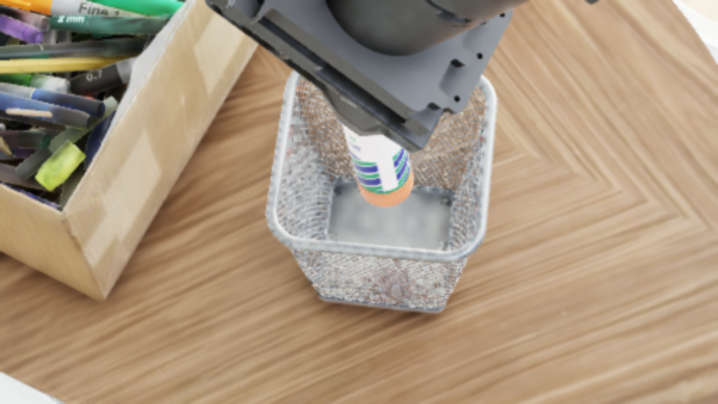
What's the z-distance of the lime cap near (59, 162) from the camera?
0.725 meters, roughly.
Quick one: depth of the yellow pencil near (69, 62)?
It's 0.755 meters away.
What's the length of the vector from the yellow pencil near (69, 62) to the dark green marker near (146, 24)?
Around 0.048 meters.
